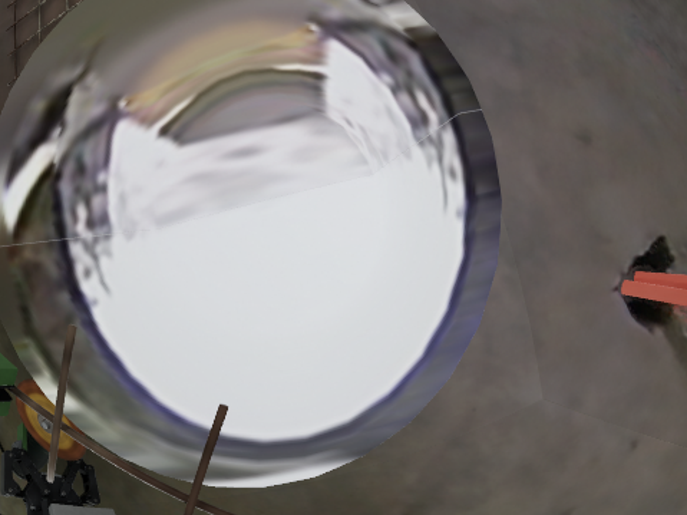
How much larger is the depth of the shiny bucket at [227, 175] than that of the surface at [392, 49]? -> 19.4 centimeters
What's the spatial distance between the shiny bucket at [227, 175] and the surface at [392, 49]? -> 24.7 centimeters
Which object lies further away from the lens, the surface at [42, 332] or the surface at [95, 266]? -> The surface at [95, 266]
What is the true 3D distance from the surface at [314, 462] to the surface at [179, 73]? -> 30.2 centimeters
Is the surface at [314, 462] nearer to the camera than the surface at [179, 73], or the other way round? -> The surface at [314, 462]
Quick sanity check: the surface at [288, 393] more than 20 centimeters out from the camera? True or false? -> True
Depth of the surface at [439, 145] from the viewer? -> 20.0 centimeters
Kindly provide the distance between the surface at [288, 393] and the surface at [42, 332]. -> 18.0 centimeters
